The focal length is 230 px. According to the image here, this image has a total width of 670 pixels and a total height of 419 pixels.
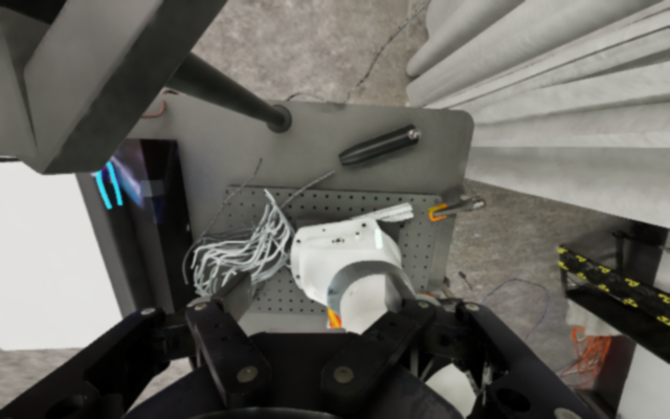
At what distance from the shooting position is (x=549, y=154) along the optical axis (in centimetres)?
66.8

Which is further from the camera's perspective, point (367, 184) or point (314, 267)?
point (367, 184)

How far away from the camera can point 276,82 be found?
1211mm

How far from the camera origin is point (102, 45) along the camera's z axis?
0.067m

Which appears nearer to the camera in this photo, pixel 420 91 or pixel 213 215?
pixel 213 215

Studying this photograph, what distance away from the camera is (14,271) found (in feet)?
1.273

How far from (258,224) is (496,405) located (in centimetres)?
48.4

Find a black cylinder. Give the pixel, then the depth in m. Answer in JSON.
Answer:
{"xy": [370, 151], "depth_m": 0.431}

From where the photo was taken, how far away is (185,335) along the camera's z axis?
98 millimetres

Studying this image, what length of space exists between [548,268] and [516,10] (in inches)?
63.45

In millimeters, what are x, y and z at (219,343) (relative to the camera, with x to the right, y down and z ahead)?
(-37, 42, 73)

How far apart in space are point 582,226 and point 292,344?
2006 millimetres

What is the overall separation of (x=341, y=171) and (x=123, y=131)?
1.333 ft

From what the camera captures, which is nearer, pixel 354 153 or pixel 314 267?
pixel 314 267

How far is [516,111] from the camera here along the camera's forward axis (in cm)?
53.7

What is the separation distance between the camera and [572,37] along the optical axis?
425mm

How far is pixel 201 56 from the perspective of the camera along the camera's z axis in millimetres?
1184

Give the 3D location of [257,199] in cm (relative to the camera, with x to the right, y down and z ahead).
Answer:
(-16.2, -2.1, 48.0)
